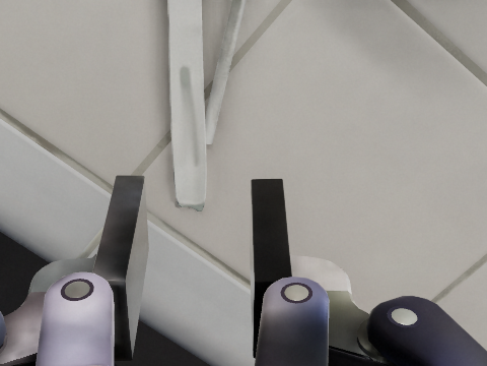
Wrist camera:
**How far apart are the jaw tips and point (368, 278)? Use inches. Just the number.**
4

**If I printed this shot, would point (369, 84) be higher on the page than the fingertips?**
yep

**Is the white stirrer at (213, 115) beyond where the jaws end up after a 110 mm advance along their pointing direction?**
nope

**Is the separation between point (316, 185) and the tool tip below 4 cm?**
nope

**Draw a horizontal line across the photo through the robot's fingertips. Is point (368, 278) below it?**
yep

